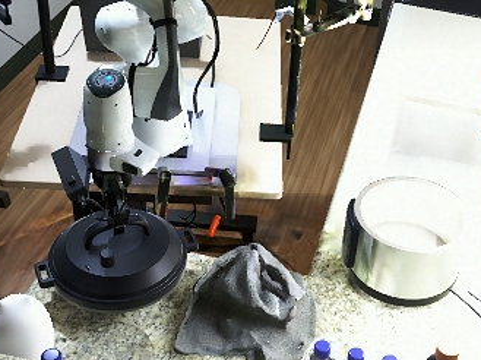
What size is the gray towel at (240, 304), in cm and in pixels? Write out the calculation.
Actual span ≈ 26.7 cm
Edge pixels: (193, 292), (315, 324)
Apparent span = √((315 − 193)² + (324 − 292)²) = 126 px
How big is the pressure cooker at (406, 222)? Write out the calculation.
Actual span ≈ 29.9 cm
Edge pixels: (387, 302), (418, 178)
Apparent span = √((418 − 387)² + (302 − 178)²) = 128 px
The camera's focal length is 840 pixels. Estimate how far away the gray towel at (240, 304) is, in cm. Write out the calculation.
Distance = focal length × actual span / apparent span = 840 × 26.7 / 126 = 178.0 cm
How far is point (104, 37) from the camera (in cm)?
184.1
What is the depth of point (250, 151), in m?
2.181
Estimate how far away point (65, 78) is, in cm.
233.0
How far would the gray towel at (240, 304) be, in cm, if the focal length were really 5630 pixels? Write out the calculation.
Distance = focal length × actual span / apparent span = 5630 × 26.7 / 126 = 1193.0 cm
